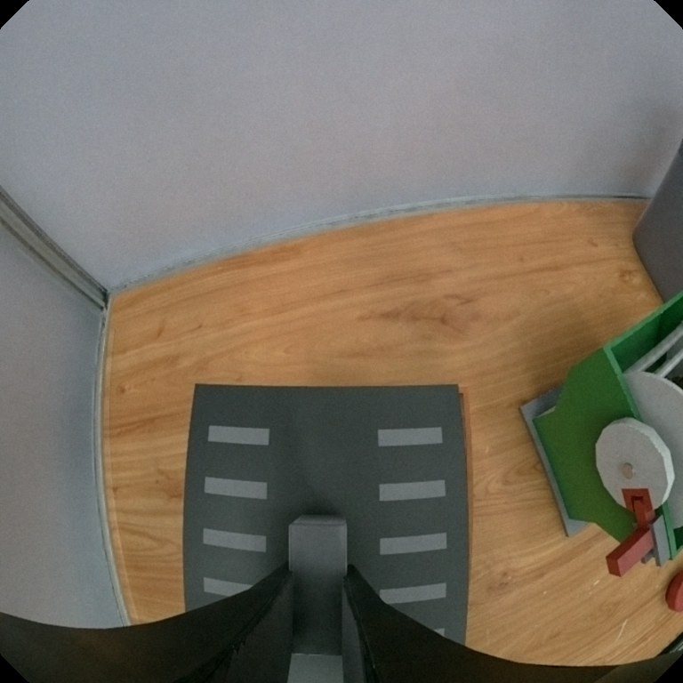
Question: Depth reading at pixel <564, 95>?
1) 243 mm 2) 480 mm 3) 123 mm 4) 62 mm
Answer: 1) 243 mm

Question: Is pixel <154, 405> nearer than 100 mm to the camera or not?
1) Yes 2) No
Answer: 2) No

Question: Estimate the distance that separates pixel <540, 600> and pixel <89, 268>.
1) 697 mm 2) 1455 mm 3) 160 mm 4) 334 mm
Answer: 1) 697 mm

